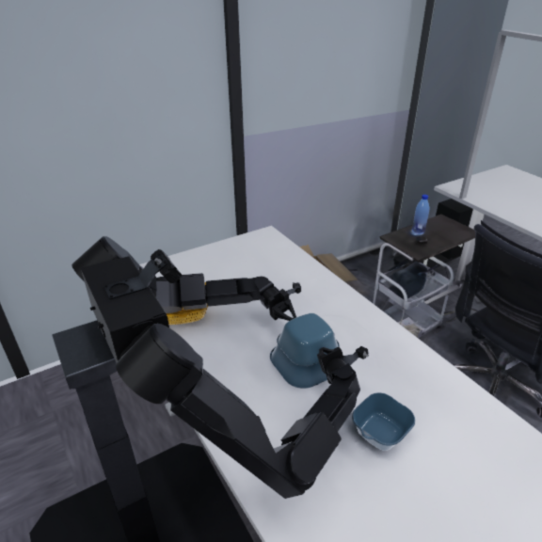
Operator: For the small blue basin at pixel (375, 426), is its width over 6 centimeters?
Robot: Yes
Operator: Say which is more distant from the camera: the small blue basin at pixel (375, 426) or the white trolley.
Robot: My answer is the white trolley.
Operator: Estimate the camera's range to the medium blue basin at pixel (314, 332).
Robot: It's 142 centimeters away.
